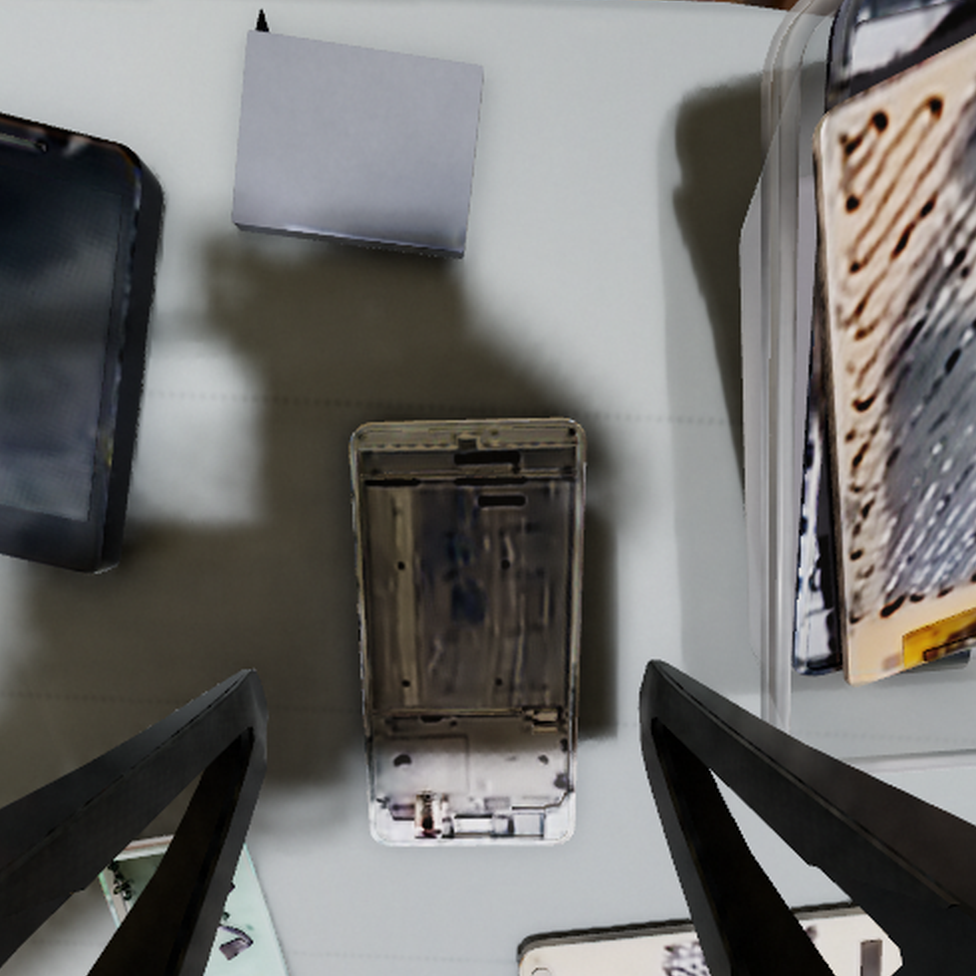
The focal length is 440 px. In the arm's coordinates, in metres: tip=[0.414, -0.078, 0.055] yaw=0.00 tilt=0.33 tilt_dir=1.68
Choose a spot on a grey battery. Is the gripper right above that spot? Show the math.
Grey battery: at (375, 144)
Going straight down, the gripper lands at: (455, 634)
Error right in the image ≈ -0.018 m
Error up in the image ≈ 0.129 m
Image right, in the arm's axes = (cos(yaw), sin(yaw)) = (cos(0.00), sin(0.00)) = (1.000, 0.000)
Image up, in the arm's axes = (-sin(yaw), cos(yaw)) = (0.000, 1.000)
Move = error right × image right + error up × image up = -0.018 × (1.000, 0.000) + 0.129 × (0.000, 1.000) = (-0.018, 0.129) m
Goal = tip + move = (0.414, -0.078) + (-0.018, 0.129) = (0.396, 0.051) m
Distance to move = √((-0.018)² + 0.129²) = 0.130 m
Lined up (within 0.02 m)? 0.130 ≥ 0.02, so no
